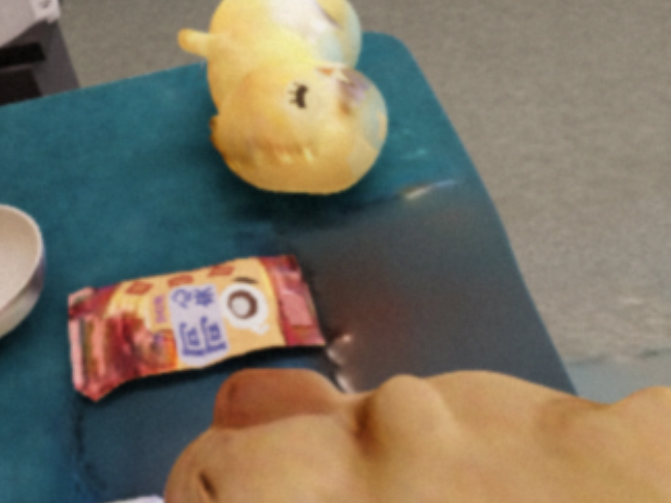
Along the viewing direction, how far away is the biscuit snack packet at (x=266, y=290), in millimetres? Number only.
494
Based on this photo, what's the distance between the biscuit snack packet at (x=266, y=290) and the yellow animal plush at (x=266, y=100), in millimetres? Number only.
132
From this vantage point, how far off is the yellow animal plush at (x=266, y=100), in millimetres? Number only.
526
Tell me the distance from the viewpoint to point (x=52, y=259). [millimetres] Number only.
548
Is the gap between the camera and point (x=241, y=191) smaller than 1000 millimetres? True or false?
true
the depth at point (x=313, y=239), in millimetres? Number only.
547
